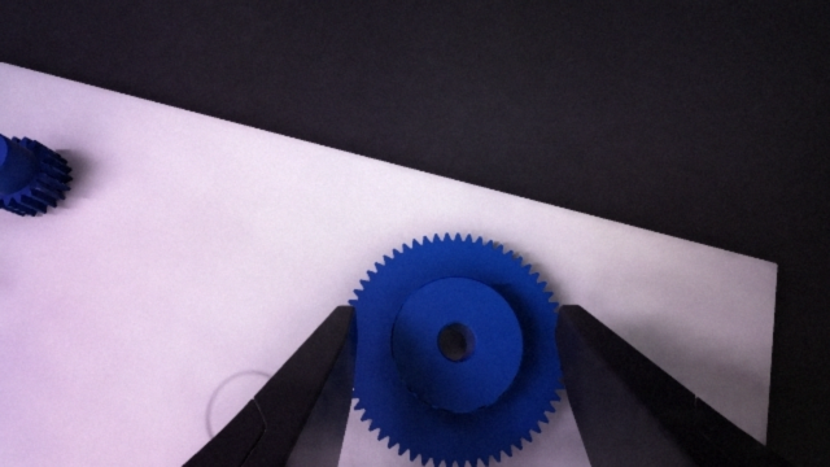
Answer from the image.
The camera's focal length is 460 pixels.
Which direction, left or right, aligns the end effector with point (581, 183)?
Right

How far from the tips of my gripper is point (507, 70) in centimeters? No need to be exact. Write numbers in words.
Ten centimetres

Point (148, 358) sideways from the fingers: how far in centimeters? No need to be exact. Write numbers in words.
Nine centimetres to the left

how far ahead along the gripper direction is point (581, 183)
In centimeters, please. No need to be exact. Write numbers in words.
Six centimetres

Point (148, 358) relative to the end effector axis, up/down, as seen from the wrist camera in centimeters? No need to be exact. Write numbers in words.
Two centimetres down

